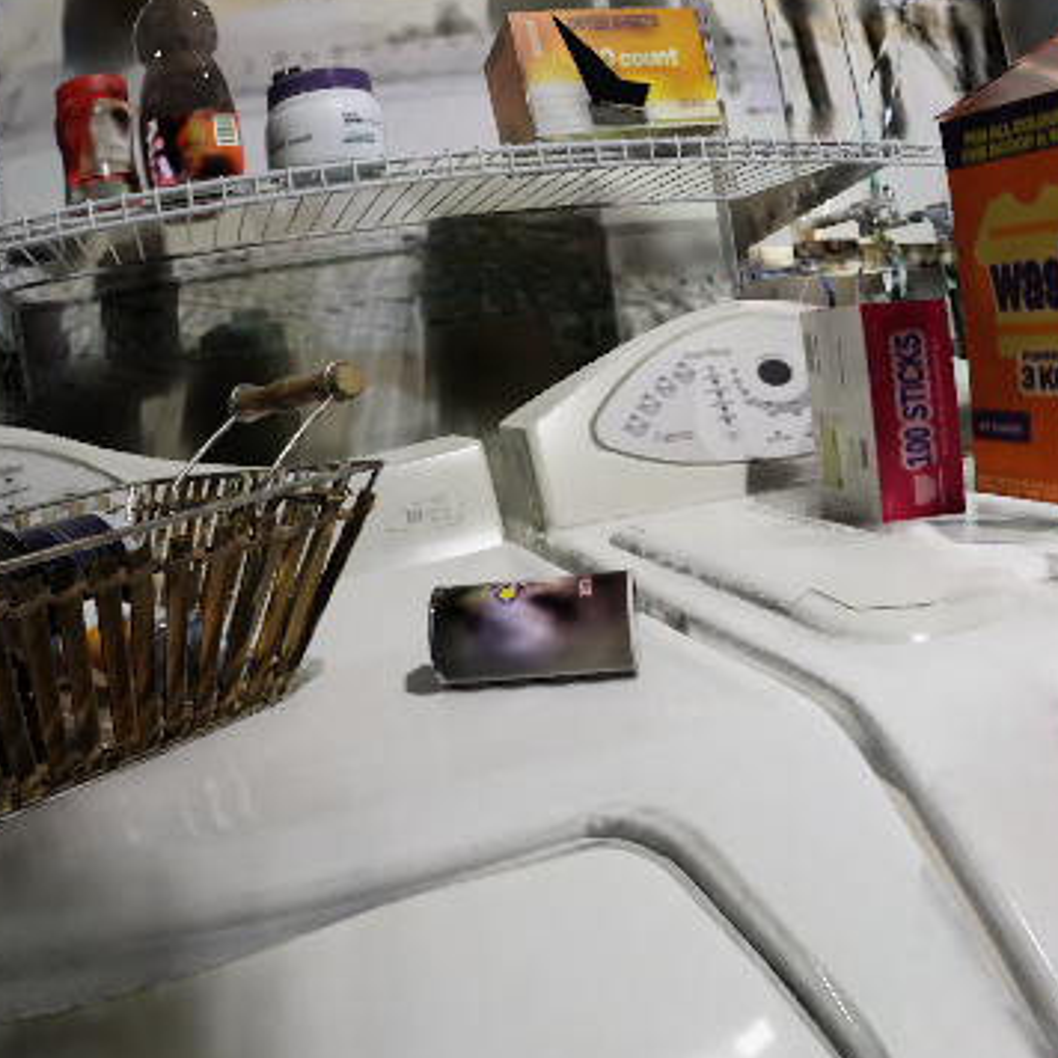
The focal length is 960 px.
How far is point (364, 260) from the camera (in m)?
1.018
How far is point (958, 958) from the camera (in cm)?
25.1
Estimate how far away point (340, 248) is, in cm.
100.9
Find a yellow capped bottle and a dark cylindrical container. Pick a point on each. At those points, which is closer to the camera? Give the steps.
Yellow capped bottle: pixel (191, 102), depth: about 65.5 cm
Dark cylindrical container: pixel (497, 622), depth: about 40.1 cm
Comparison: 40.1 < 65.5
Closer: dark cylindrical container
